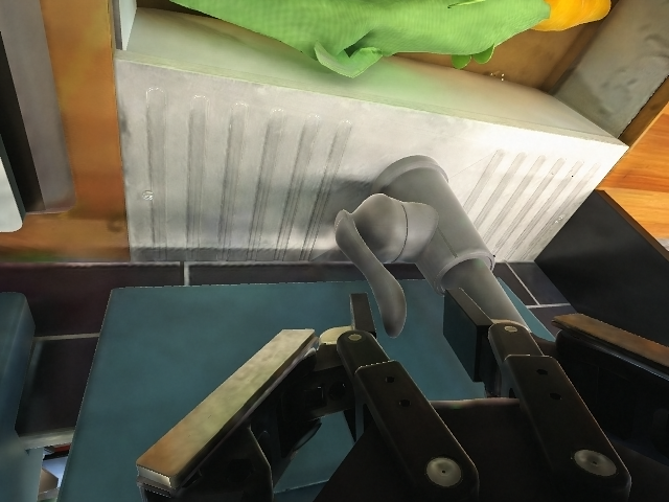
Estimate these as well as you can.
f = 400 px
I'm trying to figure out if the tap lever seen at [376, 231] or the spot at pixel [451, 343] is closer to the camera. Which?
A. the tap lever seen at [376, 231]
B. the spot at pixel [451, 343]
B
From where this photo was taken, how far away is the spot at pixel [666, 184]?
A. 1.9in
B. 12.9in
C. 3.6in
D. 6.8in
B
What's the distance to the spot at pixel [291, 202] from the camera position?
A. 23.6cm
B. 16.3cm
A
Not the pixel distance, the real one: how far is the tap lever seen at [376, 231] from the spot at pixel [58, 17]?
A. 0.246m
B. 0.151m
B
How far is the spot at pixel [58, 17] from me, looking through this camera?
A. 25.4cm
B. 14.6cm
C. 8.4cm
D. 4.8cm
B
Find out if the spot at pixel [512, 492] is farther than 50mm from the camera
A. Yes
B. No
A
